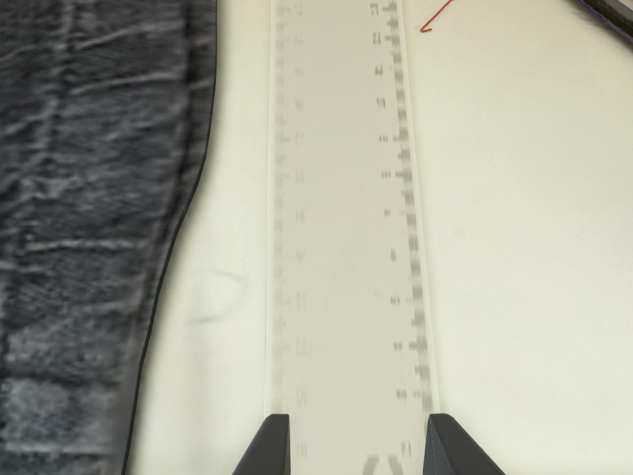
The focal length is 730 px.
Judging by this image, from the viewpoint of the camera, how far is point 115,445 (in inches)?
5.32

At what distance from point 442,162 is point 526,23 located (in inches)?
1.94

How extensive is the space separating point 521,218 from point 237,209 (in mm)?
63

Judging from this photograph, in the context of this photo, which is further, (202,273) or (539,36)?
(539,36)

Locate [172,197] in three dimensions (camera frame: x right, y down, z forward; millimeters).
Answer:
(-31, -9, 159)

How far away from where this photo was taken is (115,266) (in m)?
0.151

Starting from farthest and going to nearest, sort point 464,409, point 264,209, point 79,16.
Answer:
1. point 79,16
2. point 264,209
3. point 464,409

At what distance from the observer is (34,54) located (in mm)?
177

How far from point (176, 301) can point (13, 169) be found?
0.159ft

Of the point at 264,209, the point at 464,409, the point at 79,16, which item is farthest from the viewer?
the point at 79,16

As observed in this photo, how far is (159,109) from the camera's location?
0.558 feet

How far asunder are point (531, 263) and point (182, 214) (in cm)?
7.6

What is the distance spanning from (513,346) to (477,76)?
0.069 m

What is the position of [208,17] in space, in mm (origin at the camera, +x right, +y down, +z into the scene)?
(-27, -55, 184)

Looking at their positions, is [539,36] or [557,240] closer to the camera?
[557,240]

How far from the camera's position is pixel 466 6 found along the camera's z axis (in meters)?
0.191

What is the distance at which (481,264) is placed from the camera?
0.514 ft

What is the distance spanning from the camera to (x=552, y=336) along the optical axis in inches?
5.88

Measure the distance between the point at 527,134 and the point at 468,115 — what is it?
15 mm

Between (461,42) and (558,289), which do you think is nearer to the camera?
(558,289)

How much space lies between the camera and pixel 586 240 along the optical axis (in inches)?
6.28

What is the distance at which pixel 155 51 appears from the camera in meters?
0.178

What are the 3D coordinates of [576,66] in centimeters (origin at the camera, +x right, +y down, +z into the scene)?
(6.5, -4.2, 18.2)
